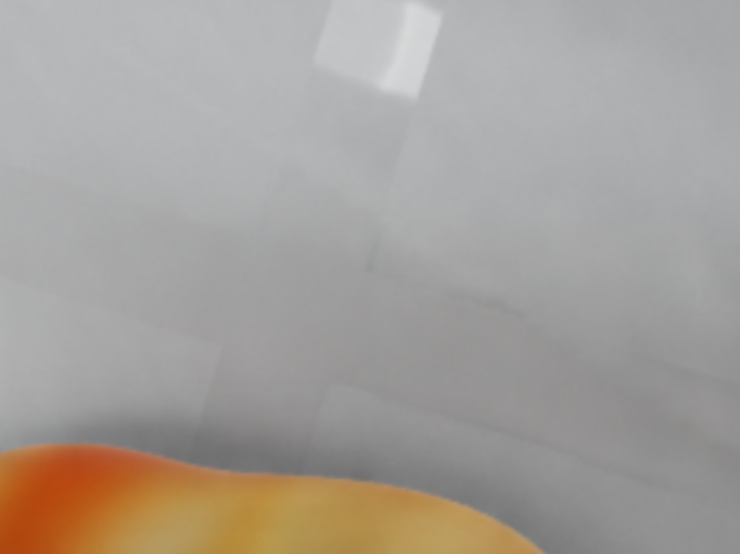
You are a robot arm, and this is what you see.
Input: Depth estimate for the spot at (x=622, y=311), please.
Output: 18.2 cm from the camera.
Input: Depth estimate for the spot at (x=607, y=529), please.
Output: Somewhere near 17.9 cm.
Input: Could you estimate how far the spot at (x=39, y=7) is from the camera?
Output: 19.2 cm from the camera.
